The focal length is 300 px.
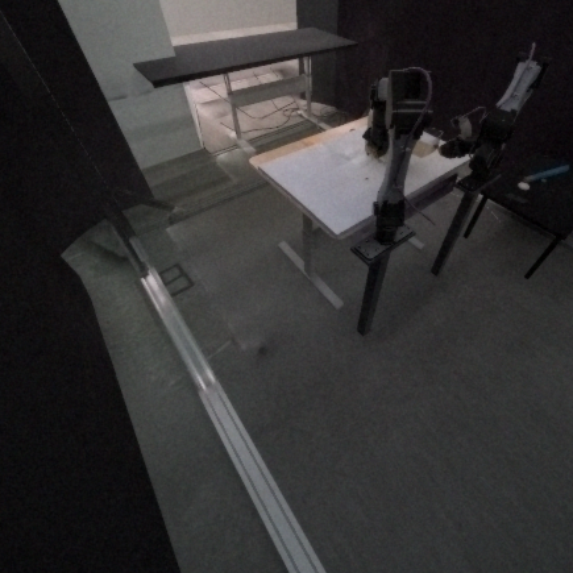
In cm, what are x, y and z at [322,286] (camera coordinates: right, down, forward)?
(18.3, -1.0, 149.9)

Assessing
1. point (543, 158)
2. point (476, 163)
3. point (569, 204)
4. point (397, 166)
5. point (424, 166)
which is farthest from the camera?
point (543, 158)

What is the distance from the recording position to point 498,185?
136.6 cm

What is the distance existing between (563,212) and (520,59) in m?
0.893

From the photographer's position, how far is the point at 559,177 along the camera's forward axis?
53.95 inches

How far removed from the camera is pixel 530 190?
1.325m

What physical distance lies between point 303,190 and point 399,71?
0.558m

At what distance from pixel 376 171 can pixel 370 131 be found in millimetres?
220

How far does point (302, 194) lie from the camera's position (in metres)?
1.058

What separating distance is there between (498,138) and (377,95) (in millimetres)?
389

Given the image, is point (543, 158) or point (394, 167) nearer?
point (394, 167)

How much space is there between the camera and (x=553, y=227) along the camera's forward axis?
1172 millimetres

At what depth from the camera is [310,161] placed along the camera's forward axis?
1.180 m

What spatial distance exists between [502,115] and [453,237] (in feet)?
2.079

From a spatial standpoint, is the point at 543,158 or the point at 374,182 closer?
the point at 374,182

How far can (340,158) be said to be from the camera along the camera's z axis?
1180mm

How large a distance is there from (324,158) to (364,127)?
360mm

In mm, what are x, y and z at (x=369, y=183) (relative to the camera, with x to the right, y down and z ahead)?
(318, -396, 1070)

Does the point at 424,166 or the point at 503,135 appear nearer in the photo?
the point at 503,135

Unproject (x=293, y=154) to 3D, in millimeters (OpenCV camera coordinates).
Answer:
(28, -565, 1216)

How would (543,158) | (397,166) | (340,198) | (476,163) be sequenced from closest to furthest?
(397,166)
(476,163)
(340,198)
(543,158)

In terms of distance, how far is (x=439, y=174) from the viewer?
1077 millimetres

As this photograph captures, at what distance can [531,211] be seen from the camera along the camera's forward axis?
4.064 ft
